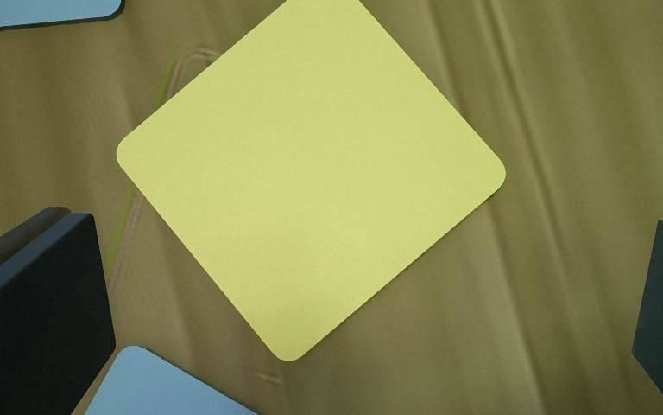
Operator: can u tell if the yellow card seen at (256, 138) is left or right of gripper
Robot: left
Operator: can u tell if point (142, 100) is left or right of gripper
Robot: left
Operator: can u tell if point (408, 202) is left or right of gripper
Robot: right
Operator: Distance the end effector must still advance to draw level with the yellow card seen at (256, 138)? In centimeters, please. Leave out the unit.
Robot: 7.7
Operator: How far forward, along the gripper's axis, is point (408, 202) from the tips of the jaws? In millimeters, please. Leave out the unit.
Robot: 70
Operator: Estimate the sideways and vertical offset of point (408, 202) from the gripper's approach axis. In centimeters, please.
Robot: 1.2 to the right; 1.4 down
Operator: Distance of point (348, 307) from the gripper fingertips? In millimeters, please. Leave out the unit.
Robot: 70
